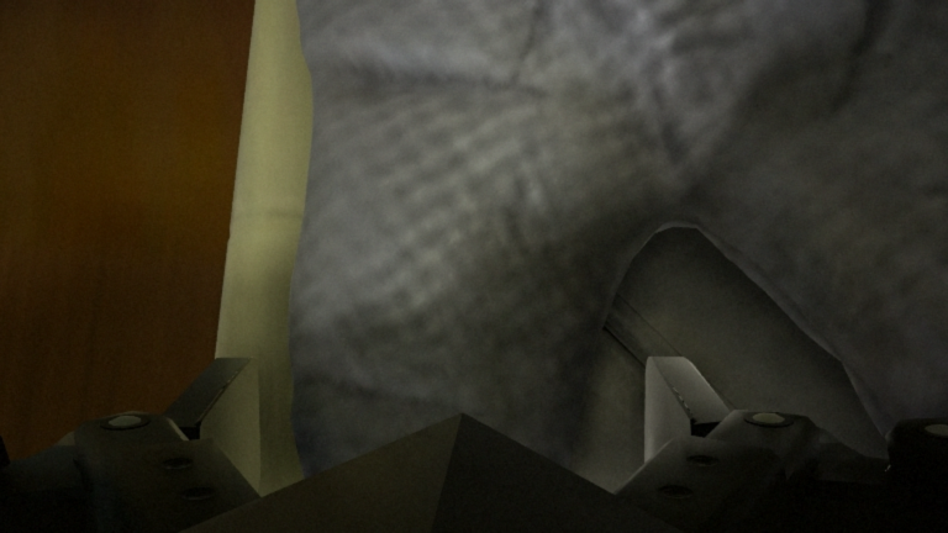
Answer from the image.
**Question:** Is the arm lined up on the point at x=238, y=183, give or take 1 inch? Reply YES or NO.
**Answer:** NO

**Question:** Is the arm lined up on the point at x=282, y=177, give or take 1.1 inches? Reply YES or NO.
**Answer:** NO

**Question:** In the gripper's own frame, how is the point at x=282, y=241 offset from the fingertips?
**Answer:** Left: 1.2 inches, then up: 1.0 inches, then forward: 0.8 inches

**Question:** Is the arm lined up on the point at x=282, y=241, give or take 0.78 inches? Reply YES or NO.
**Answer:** NO

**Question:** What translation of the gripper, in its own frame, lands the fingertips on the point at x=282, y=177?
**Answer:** Left: 1.3 inches, then up: 1.4 inches, then forward: 1.0 inches

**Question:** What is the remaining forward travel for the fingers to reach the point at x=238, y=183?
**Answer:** Around 1 inch

